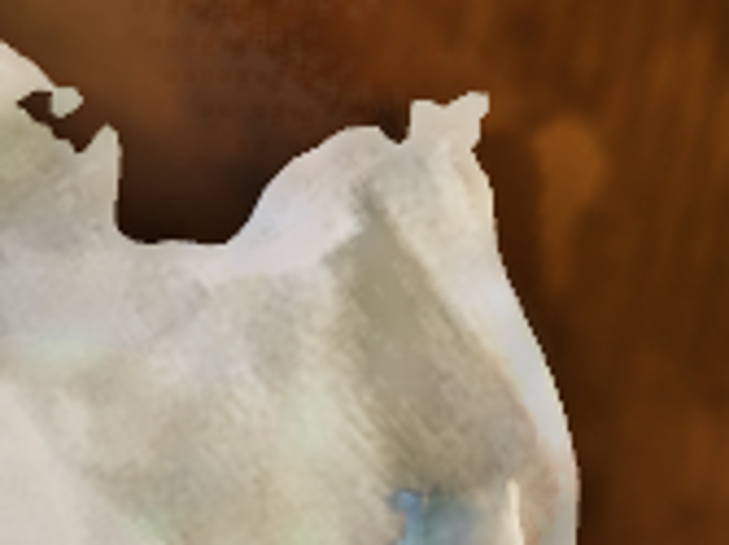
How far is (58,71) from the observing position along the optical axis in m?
0.165

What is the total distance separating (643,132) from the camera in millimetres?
164

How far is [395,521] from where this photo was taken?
161 mm

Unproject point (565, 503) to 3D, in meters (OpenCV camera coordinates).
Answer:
(0.015, 0.018, 0.162)

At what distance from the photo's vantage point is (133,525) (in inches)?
6.39

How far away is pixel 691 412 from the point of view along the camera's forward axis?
168 millimetres

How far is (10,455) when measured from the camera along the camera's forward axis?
0.162 meters

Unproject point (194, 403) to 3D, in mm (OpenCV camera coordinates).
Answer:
(-13, 10, 162)

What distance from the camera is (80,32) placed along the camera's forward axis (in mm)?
164

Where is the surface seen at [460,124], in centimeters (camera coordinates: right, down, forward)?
(0.7, -1.1, 16.3)

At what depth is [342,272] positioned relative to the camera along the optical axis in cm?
16.1

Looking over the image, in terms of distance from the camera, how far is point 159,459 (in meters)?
0.163
